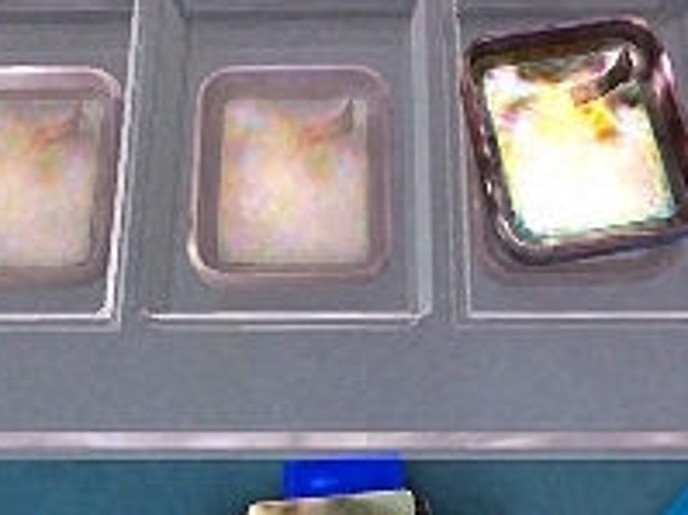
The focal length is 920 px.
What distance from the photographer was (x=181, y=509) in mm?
170

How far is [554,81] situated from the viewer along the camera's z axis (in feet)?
0.577

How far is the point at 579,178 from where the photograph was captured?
0.170 metres

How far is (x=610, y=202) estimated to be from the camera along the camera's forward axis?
0.168 metres

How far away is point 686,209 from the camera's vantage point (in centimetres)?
16.8

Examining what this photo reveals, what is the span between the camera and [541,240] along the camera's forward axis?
16.7 cm

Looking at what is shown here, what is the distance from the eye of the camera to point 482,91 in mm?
176

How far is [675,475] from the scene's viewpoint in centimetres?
16.9

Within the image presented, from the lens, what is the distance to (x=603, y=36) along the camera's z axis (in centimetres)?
17.8
